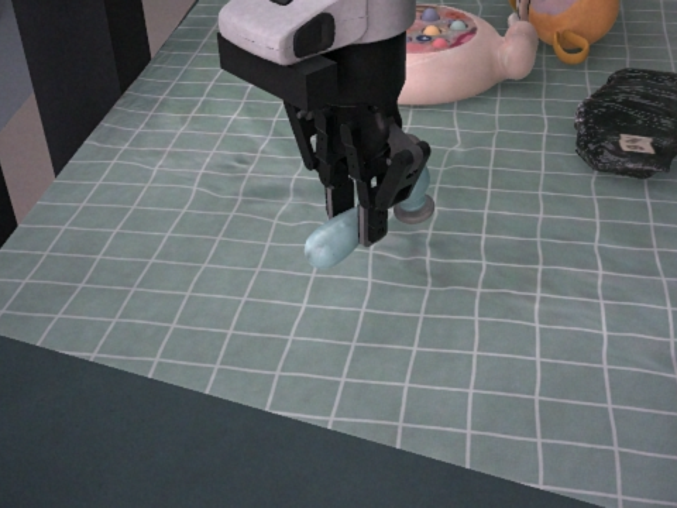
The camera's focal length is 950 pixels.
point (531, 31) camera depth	42 inches
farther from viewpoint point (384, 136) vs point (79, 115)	Point (79, 115)
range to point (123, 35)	57 inches
